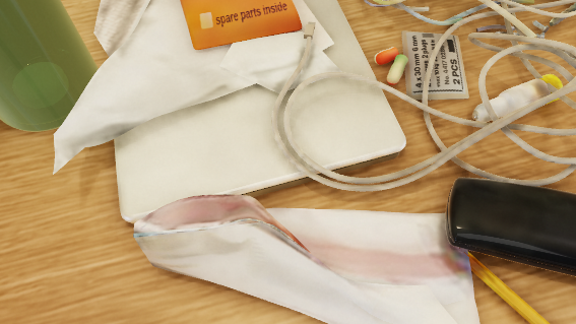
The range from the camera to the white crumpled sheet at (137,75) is 37.7 cm.
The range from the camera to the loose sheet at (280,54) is 40.2 cm.
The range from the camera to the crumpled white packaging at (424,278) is 31.5 cm.
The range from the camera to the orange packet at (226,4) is 42.2 cm.
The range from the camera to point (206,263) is 30.6 cm.
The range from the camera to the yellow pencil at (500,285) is 30.8 cm.
